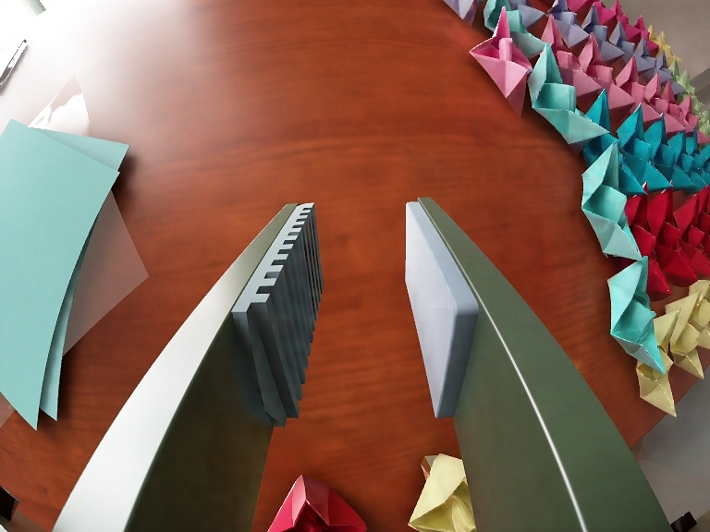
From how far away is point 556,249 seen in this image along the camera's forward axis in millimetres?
152

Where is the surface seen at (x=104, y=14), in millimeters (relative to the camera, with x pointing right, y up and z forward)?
(-204, 205, 136)

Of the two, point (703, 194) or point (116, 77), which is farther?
point (703, 194)

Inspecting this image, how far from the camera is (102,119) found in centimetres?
12.6

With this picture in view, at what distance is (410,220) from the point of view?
0.231 ft

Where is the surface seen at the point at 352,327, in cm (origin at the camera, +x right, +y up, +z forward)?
(-0.1, -2.6, 13.0)

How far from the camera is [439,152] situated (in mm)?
149

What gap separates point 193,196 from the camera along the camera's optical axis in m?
0.13

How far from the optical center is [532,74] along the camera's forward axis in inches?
6.40

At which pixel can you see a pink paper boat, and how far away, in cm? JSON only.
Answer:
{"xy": [507, 78], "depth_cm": 15.2}

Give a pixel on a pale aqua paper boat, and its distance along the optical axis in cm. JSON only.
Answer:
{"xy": [597, 205], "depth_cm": 15.0}

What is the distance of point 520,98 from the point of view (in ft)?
0.50

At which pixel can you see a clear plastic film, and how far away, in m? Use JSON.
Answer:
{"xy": [111, 268], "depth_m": 0.115}

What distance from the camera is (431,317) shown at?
0.164 ft

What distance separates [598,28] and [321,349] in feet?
1.27

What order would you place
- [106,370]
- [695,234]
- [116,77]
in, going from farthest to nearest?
[695,234] → [116,77] → [106,370]

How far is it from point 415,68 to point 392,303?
0.444ft

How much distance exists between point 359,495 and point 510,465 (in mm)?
131

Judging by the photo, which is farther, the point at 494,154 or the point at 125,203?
the point at 494,154

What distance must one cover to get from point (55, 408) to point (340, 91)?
22.6 centimetres
